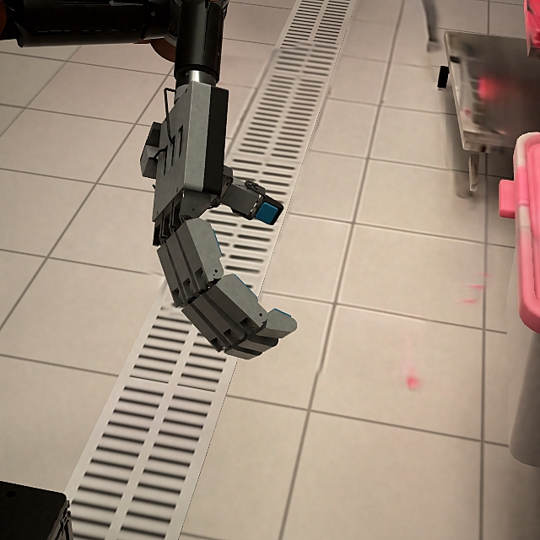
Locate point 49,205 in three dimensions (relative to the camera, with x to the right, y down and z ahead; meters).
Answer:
(-0.504, -0.147, 2.114)

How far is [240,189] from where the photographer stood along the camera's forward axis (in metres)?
1.00

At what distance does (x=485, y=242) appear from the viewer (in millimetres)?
2092

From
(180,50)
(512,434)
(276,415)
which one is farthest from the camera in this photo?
(276,415)

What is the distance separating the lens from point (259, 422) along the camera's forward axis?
5.300ft

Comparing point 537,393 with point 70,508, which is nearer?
point 537,393

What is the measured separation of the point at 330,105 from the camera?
2.59 metres

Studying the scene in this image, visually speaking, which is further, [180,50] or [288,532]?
[288,532]

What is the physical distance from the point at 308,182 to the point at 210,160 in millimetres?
1403

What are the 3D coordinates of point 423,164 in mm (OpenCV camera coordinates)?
(392, -269, 2356)

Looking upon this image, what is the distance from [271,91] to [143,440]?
1.35 metres

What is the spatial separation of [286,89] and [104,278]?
38.77 inches

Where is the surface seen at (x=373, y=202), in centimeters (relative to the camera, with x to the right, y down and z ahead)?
(24.5, -15.9, 219.8)

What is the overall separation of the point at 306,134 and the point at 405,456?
1109 mm

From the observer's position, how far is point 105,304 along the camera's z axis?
184.7 cm

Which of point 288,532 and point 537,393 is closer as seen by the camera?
point 537,393

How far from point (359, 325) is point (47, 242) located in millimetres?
698

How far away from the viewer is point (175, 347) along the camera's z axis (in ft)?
5.76

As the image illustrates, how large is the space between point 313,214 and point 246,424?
680 mm

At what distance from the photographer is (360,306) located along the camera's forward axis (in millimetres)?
1885

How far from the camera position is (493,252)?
2062 mm

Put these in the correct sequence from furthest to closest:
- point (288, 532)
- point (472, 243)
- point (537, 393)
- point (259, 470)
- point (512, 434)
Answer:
1. point (472, 243)
2. point (259, 470)
3. point (288, 532)
4. point (512, 434)
5. point (537, 393)

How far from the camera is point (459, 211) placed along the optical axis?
2.19m
